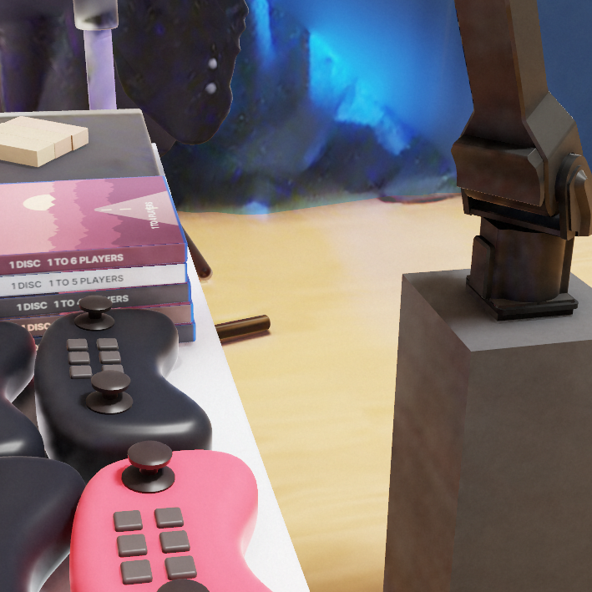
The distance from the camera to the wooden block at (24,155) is 30.9 inches.
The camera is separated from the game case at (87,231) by 23.6 inches.
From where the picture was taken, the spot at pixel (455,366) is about 25.7 inches away.
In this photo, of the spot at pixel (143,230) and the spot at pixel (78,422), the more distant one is the spot at pixel (143,230).
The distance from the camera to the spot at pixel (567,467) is 26.9 inches.
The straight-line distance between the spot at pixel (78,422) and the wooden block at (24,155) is 15.4 inches.
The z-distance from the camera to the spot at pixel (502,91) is 22.6 inches.
